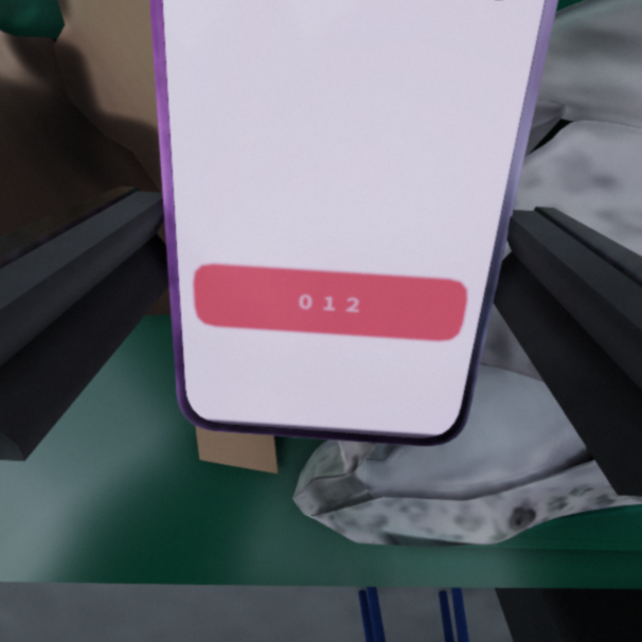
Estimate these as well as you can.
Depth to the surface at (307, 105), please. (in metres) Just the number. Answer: 0.087
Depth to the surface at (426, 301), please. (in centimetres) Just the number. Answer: 10.1
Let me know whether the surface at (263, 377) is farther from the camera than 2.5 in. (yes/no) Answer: Yes.
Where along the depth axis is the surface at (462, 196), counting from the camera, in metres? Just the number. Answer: 0.092
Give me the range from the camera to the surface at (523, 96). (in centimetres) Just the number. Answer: 8.5
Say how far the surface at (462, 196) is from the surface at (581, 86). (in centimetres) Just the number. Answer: 10.1
